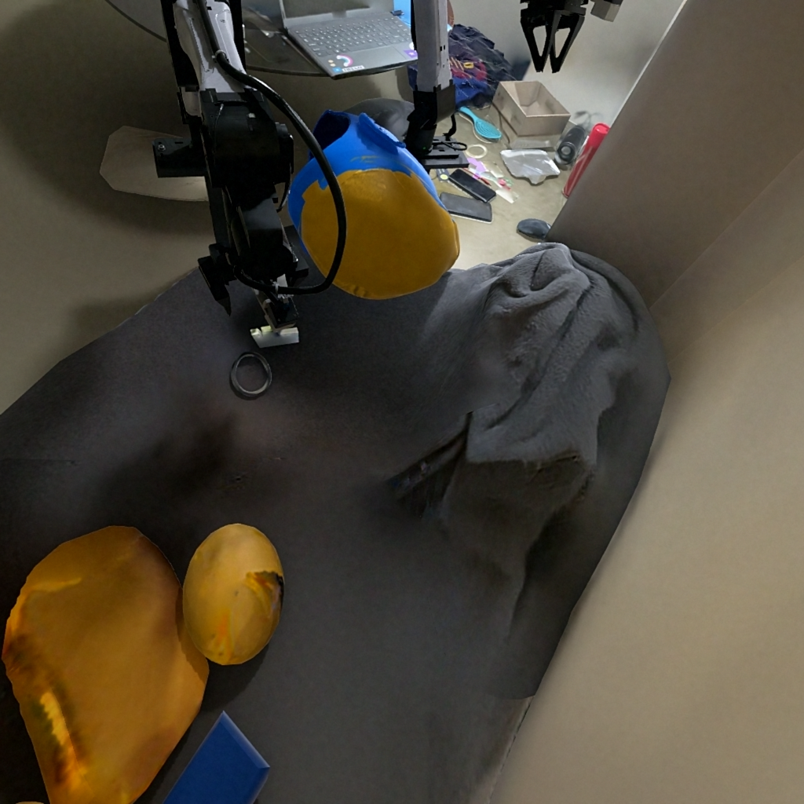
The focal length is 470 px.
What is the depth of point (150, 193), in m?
1.208
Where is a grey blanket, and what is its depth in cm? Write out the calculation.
Location: (561, 315)
Endpoints: (470, 684), (591, 255)
Size in the image = √((591 - 470)² + (684 - 255)²) = 446 px
True size ≈ 69.9 cm
Distance = focal length · true size / size in the image = 470 · 69.9 / 446 = 73.7 cm
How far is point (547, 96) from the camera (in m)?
1.743
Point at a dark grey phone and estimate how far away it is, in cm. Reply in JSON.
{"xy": [484, 213], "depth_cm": 150.7}
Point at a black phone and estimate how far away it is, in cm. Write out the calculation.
Location: (463, 183)
Endpoints: (452, 173), (491, 199)
Size in the image = √((491 - 452)² + (199 - 173)²) = 47 px
True size ≈ 15.7 cm
Distance = focal length · true size / size in the image = 470 · 15.7 / 47 = 157.0 cm
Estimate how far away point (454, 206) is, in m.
1.492
